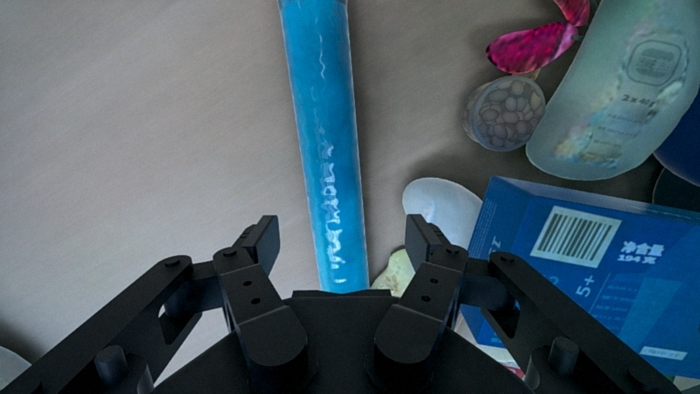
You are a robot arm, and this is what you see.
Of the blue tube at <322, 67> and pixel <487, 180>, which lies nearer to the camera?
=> The blue tube at <322, 67> is the nearer one.
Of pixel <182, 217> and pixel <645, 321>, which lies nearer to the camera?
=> Pixel <645, 321> is the nearer one.
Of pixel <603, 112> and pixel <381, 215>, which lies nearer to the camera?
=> Pixel <603, 112> is the nearer one.
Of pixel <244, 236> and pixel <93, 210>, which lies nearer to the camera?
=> Pixel <244, 236> is the nearer one.
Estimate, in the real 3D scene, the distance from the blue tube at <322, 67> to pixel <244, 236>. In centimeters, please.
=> 11.7 centimeters or so.
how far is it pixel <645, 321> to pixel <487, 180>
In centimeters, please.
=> It comes to 13.6 centimeters.
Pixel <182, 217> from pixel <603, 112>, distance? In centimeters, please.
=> Approximately 33.9 centimeters.
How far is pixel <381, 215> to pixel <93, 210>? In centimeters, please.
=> Close to 26.3 centimeters.
